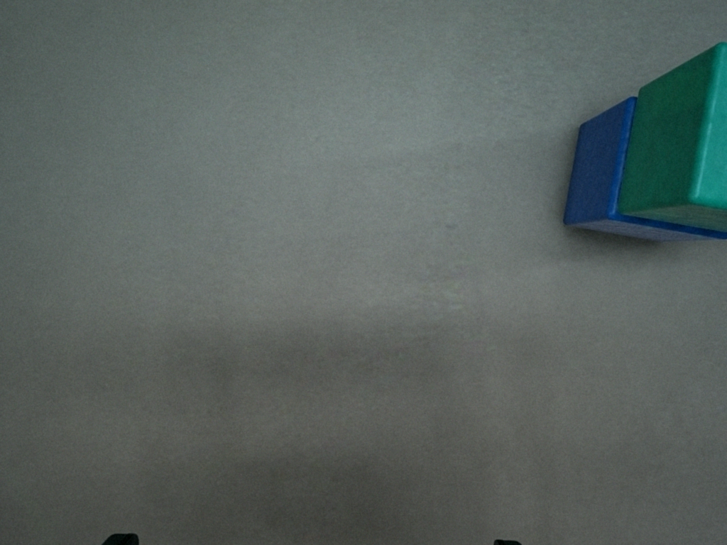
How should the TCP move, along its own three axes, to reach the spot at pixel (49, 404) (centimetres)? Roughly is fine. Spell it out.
Fourteen centimetres to the left; one centimetre up; twelve centimetres forward.

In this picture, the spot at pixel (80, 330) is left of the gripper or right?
Left.

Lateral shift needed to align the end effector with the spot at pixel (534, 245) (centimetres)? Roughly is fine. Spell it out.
Nine centimetres to the right.

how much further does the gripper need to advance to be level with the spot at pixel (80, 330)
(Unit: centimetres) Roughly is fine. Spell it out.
Twelve centimetres.

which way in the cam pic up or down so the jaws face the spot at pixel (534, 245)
Up.

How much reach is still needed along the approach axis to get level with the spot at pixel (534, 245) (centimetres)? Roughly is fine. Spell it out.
Thirteen centimetres.

